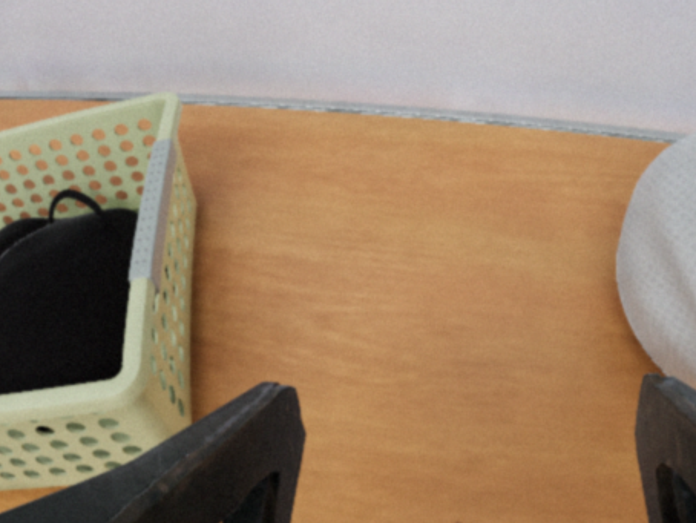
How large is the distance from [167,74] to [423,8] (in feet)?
0.828

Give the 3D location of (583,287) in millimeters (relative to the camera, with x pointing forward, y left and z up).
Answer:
(303, -128, -16)

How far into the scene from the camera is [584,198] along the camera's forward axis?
351mm

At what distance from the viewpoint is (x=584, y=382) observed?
10.41 inches

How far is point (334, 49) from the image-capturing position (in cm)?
45.1

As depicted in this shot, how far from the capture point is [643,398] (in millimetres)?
84

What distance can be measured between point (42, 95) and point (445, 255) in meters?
0.476

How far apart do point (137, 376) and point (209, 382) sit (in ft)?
0.300

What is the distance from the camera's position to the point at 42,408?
0.201m

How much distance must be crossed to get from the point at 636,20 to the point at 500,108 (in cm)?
13.1

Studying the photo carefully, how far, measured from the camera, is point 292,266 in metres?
0.343

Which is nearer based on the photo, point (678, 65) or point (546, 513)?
point (546, 513)

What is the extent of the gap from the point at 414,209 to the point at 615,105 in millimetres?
195

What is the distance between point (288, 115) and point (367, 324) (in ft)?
0.692

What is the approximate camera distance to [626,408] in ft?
0.822

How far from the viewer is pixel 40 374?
278 millimetres

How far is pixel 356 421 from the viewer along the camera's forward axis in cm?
27.1

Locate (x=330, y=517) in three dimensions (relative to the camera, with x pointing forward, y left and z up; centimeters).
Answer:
(24.1, 1.3, -11.0)

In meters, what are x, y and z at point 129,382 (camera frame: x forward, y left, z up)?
(0.204, 0.081, -0.044)
